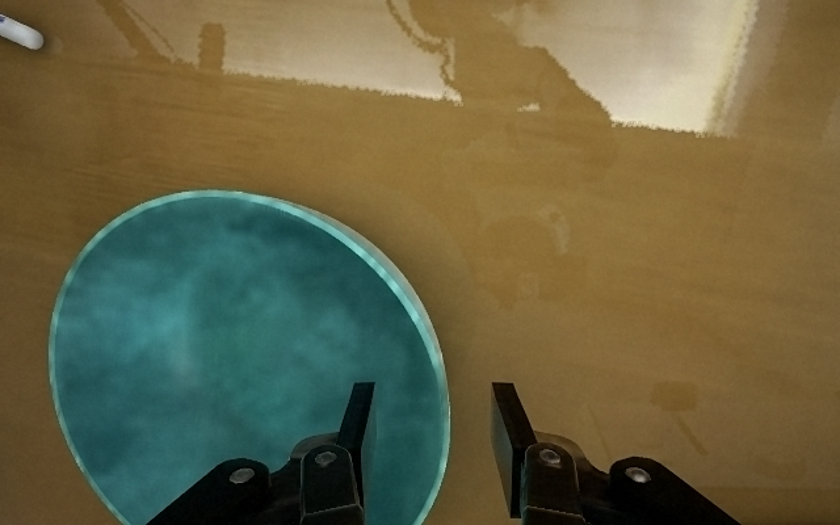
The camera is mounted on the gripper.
point 264,332 along-axis offset from the fingertips:
9.1 centimeters
point 796,214 along-axis offset from the fingertips:
5.1 centimeters
point 597,323 along-axis offset from the fingertips:
6.4 centimeters
tool-frame planar gripper move to point 796,214:
Right by 15.4 centimeters; up by 5.9 centimeters
point 264,332 side relative to gripper (left/right):
Left
point 597,323 L/R of the fingertips:
Right
